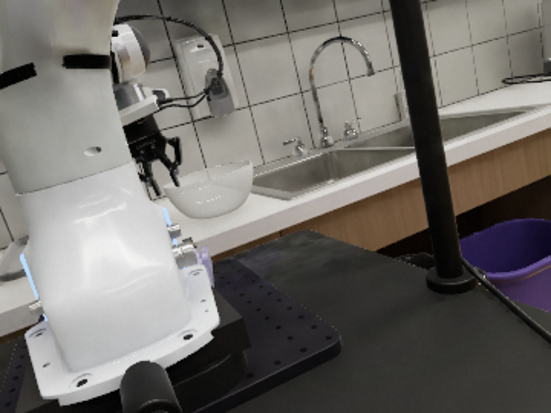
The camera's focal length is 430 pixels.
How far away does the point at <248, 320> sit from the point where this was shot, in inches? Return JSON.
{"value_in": 17.4}
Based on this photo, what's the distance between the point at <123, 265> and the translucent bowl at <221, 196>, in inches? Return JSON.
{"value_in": 20.9}
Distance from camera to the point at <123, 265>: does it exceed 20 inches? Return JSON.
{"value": false}
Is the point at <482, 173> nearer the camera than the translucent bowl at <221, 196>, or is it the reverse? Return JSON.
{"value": "translucent bowl at <221, 196>"}
